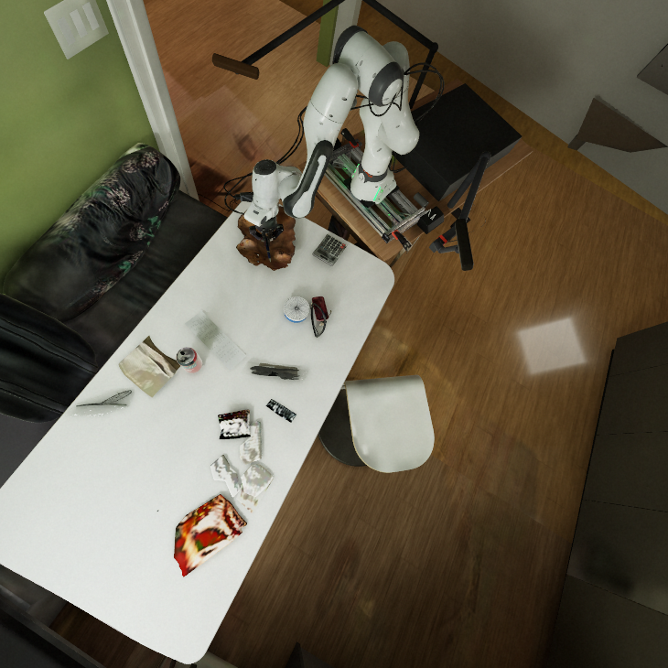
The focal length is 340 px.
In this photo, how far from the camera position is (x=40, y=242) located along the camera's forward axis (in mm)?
1287

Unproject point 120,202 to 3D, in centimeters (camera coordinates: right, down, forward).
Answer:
(-89.3, -55.0, 140.8)

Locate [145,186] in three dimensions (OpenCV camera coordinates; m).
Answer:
(-0.819, -0.641, 1.461)

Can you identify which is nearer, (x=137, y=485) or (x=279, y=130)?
(x=137, y=485)

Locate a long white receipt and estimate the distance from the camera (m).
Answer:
(211, 334), 1.258 m

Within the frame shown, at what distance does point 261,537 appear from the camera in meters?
1.071

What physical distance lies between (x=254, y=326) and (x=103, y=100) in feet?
3.345

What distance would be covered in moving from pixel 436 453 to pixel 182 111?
291.3cm

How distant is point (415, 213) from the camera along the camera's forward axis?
1566mm

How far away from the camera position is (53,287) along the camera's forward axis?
4.259 feet

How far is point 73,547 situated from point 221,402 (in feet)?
1.859

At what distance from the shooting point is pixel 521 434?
214.6 centimetres

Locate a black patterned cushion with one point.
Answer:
[69, 254]

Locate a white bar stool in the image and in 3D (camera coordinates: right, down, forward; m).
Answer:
(400, 423), at (0.283, 0.380, 1.462)

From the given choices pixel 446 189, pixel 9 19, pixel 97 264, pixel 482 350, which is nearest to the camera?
pixel 9 19

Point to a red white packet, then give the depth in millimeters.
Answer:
(219, 516), 1052 millimeters

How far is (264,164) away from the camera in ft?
3.485

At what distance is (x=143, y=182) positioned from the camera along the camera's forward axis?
4.749 ft

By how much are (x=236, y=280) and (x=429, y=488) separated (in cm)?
154.0

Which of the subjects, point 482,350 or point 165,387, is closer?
point 165,387

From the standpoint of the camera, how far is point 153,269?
4.999 ft
